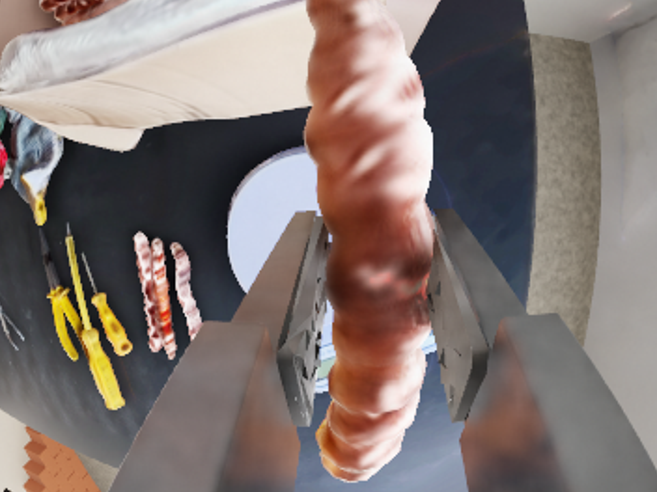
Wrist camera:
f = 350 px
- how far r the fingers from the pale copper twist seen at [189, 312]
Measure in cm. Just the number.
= 29.4
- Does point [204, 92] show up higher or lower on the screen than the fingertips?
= higher
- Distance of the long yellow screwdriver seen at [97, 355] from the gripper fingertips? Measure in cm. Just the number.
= 41.7
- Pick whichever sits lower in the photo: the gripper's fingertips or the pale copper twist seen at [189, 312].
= the pale copper twist seen at [189, 312]
